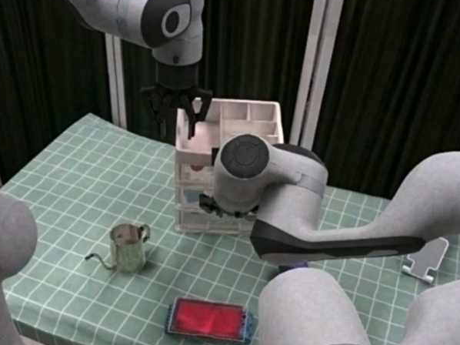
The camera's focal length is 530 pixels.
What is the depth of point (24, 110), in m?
1.669
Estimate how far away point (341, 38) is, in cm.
138.1
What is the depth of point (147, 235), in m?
1.105
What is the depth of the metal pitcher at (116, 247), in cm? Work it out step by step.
Physical size ≈ 9.3 cm
Edge pixels: (113, 269), (121, 224)
Size in pixels = √((121 - 113)² + (269 - 224)²) = 46 px
Distance from the camera = focal length · physical size / size in pixels = 530 · 9.3 / 46 = 107.2 cm
